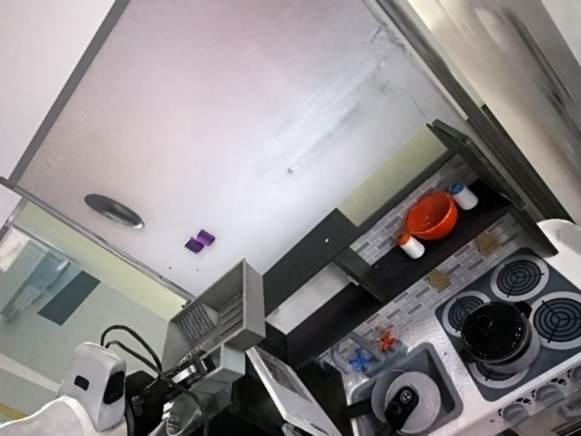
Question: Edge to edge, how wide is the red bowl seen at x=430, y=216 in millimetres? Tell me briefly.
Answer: Around 103 mm across.

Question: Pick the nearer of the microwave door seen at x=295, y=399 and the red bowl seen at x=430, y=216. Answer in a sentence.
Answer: The microwave door is closest.

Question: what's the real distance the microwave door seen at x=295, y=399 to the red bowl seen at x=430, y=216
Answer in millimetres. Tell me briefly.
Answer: Roughly 456 mm in a straight line.

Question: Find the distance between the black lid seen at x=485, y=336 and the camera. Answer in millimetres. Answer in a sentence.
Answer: It's about 683 mm away.

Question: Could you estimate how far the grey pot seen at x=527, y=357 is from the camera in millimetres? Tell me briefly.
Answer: Close to 654 mm.

